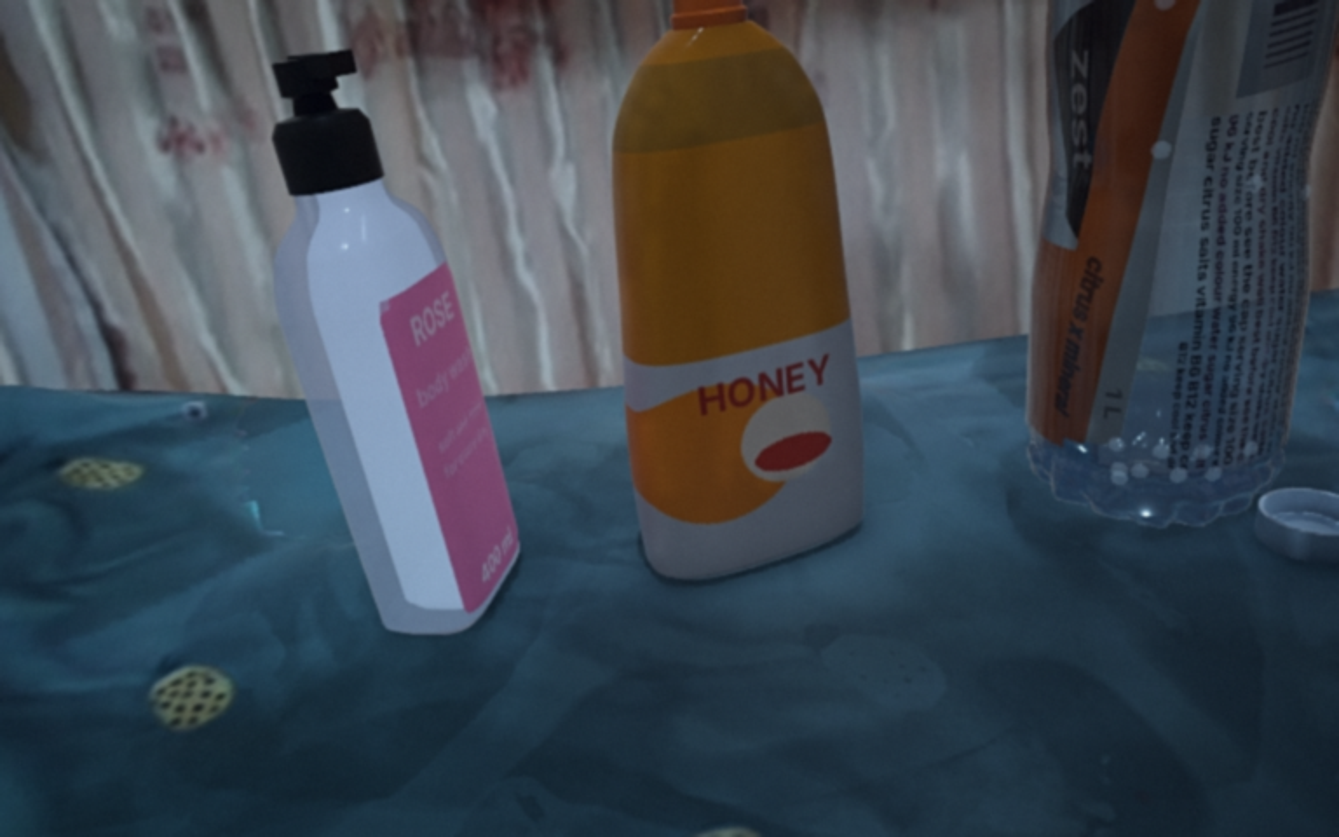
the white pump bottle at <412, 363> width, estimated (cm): 6.5
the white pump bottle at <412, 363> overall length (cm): 16.2
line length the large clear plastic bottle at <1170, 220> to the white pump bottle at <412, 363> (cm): 24.1
